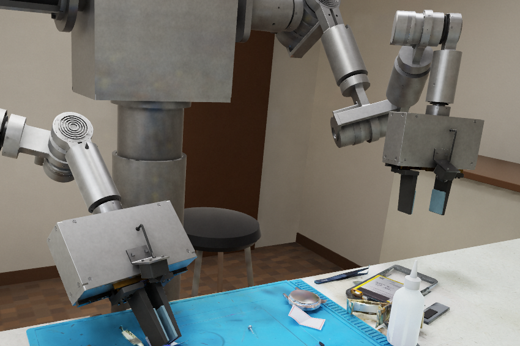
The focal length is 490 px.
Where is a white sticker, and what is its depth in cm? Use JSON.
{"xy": [306, 321], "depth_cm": 62.8}
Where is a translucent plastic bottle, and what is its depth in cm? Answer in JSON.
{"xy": [407, 318], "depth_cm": 56.5}
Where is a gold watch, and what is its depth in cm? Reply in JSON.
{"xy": [385, 316], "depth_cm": 62.8}
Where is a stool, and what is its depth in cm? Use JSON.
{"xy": [241, 230], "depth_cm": 162.9}
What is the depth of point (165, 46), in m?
0.90
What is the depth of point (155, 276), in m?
0.52
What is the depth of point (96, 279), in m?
0.51
